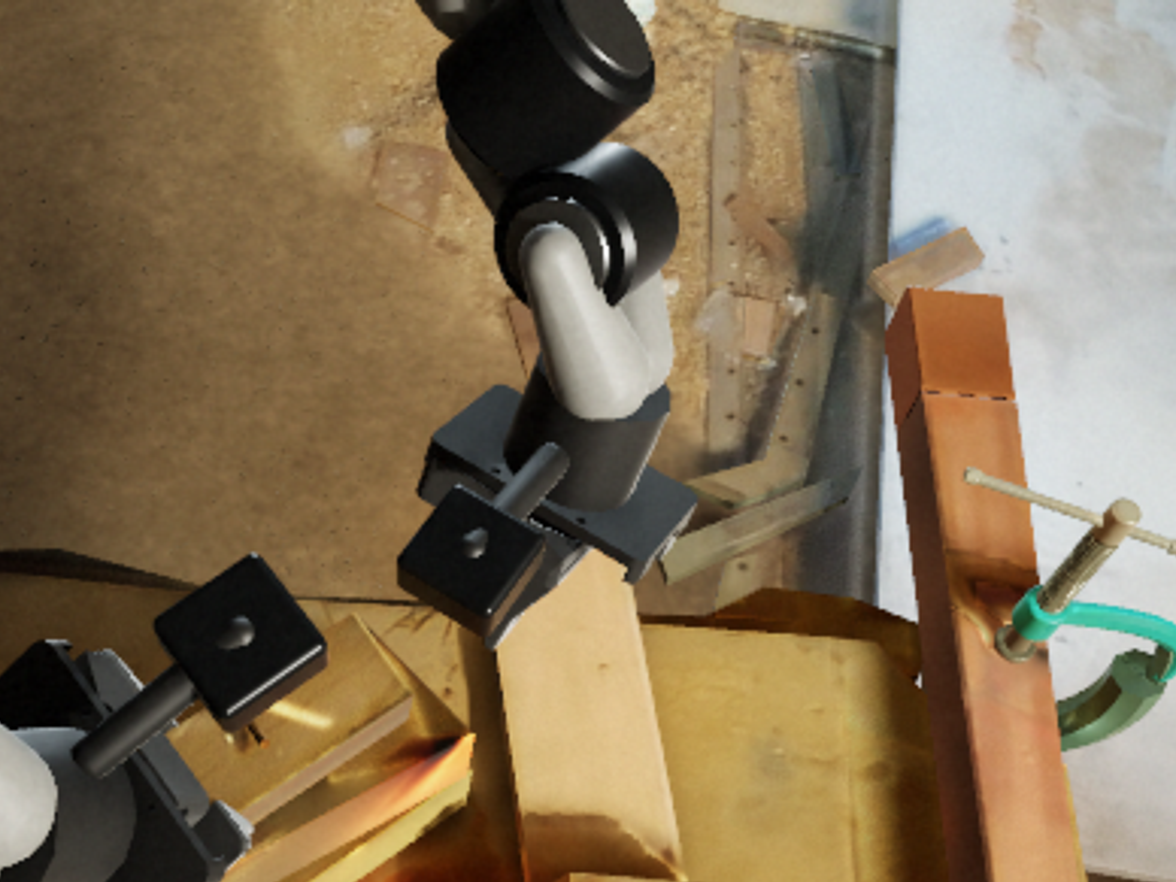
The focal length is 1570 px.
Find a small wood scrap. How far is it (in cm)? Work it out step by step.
Position in the image: (962, 253)
Opposite edges: (876, 292), (975, 244)
Span in the image = √((975 − 876)² + (292 − 244)²) = 110 px
Physical span ≈ 13.2 cm
Distance from the camera = focal length × physical span ÷ span in the image = 1570 × 13.2 ÷ 110 = 188.4 cm
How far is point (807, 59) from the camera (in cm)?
216.4
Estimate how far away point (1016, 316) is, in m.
1.767
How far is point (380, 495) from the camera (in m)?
1.757
